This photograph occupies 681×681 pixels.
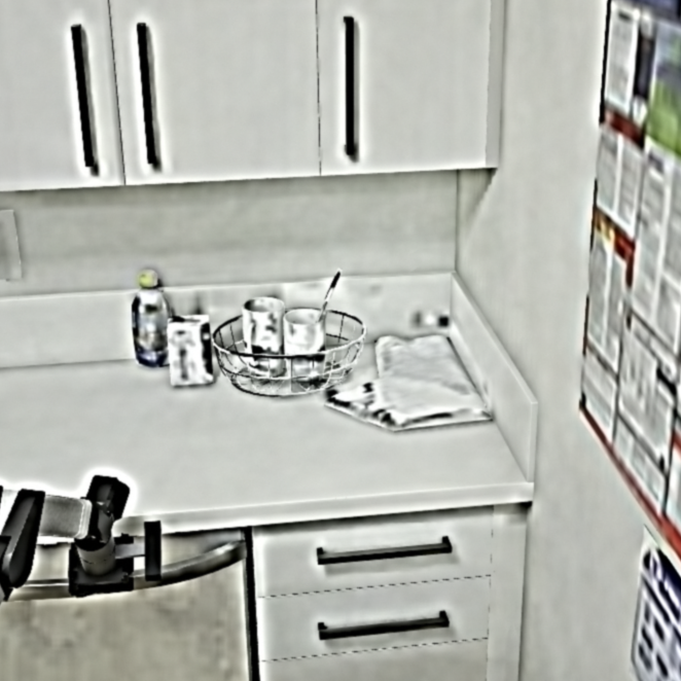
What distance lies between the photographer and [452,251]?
8.023 ft

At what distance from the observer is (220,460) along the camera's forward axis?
2.030 m

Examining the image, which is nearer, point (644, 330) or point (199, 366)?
point (644, 330)

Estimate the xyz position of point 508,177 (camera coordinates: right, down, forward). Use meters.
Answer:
(0.300, -0.291, 1.962)

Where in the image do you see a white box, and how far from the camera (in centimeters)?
(185, 345), 226.4 centimeters

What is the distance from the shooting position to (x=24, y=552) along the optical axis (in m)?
1.417

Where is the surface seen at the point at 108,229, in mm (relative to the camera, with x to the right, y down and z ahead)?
(-487, -233, 2327)

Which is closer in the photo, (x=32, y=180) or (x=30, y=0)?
(x=30, y=0)

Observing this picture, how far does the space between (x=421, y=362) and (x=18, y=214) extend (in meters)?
0.894

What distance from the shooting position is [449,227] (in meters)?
2.421

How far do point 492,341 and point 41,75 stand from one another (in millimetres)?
949

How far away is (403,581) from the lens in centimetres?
203.5

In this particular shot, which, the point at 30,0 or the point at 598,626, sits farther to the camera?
the point at 30,0

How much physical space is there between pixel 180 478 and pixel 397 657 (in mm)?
539

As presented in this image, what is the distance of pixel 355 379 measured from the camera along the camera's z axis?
232.3cm

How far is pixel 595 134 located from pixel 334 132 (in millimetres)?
587

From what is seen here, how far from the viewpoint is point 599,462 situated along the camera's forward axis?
159.4 centimetres

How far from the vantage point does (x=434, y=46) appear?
1921 mm
